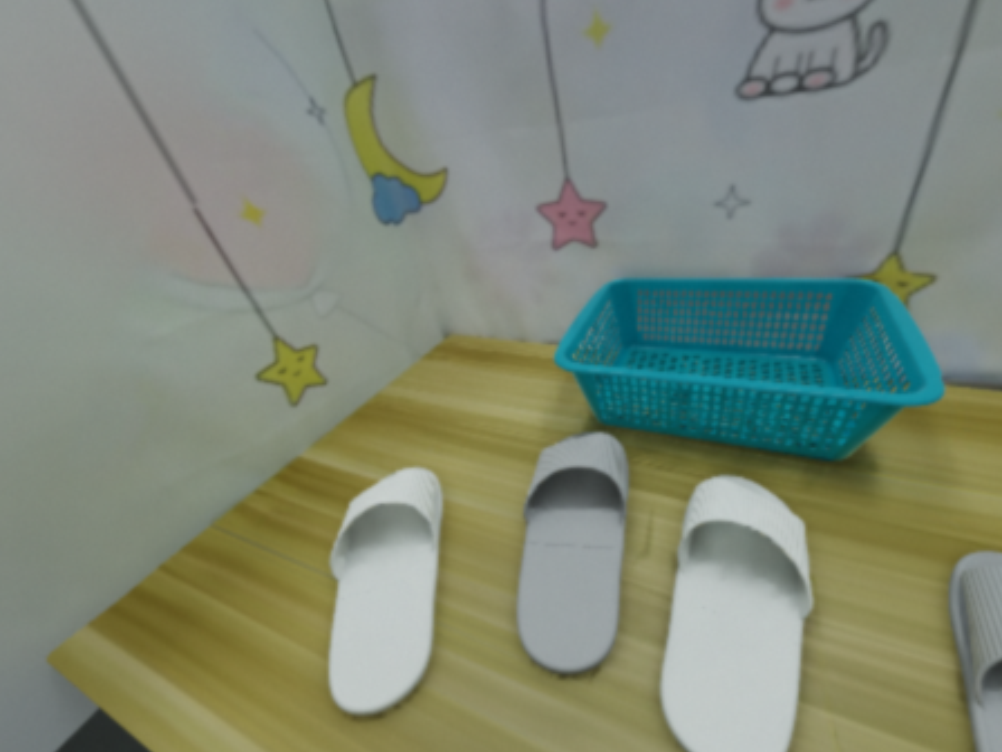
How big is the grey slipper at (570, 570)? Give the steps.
True span ~ 20.7 cm
Edge pixels: (563, 673), (580, 434)
Span in the image = sqrt((580 - 563)**2 + (673 - 434)**2) = 240 px
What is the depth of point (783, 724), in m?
0.242
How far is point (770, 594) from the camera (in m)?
0.303
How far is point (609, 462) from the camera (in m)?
0.380
